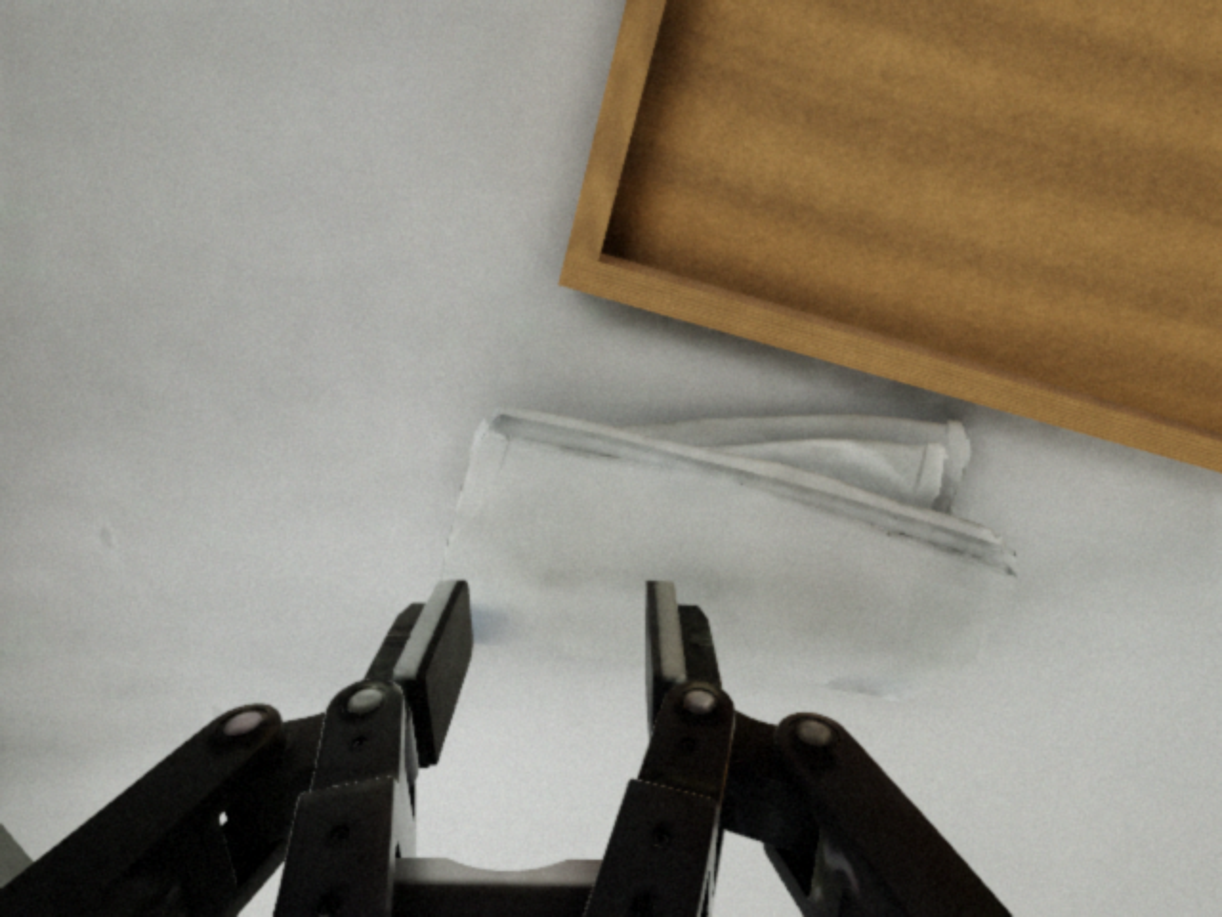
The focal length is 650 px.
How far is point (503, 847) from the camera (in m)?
0.29
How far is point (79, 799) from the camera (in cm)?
27.7
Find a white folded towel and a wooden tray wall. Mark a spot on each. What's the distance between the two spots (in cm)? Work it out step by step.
White folded towel: pixel (537, 535), depth ≈ 17.5 cm
Wooden tray wall: pixel (848, 341), depth ≈ 16.5 cm
Difference in the image plane ≈ 9.4 cm
Depth difference = 17.5 - 16.5 = 1.0 cm
Distance = √(difference in the image plane² + depth difference²) = √(9.4² + 1.0²) = 9.5 cm
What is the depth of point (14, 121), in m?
0.17
